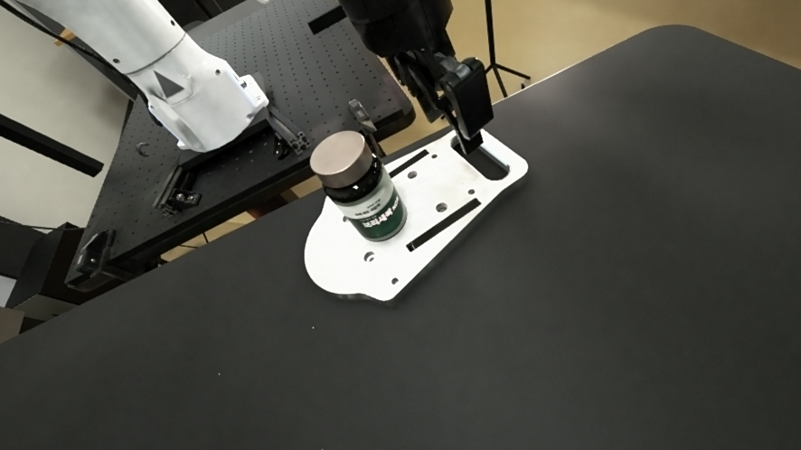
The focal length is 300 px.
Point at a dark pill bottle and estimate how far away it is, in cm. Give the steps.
Pixel: (376, 217)
Edges: (345, 217), (395, 186)
Size in the image = sqrt((395 - 345)**2 + (217 - 186)**2) = 59 px
Actual size ~ 6.1 cm
Depth = focal length * actual size / size in the image = 300 * 6.1 / 59 = 31.0 cm
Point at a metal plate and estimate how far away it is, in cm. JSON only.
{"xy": [437, 207], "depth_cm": 35.8}
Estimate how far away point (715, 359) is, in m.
0.228
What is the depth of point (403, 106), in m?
0.533
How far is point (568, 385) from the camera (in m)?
0.246
